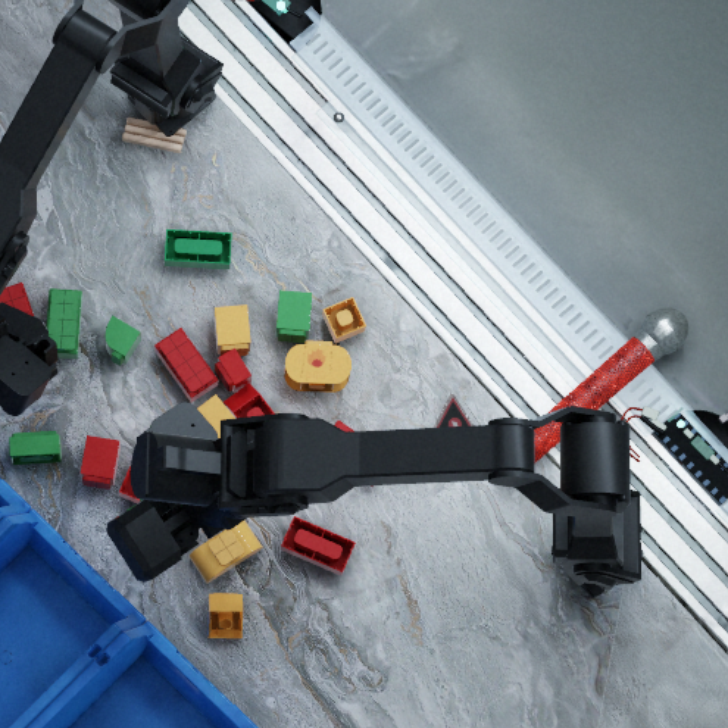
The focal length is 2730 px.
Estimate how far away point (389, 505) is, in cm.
261.8
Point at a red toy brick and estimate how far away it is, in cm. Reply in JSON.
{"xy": [187, 359], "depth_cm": 261.8}
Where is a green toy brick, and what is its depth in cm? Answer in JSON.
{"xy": [43, 444], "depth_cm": 259.4}
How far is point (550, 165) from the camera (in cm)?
268.0
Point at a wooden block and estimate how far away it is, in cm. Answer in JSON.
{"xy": [138, 136], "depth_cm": 267.5}
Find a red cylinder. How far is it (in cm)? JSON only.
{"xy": [612, 378], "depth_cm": 260.4}
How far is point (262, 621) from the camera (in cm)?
259.7
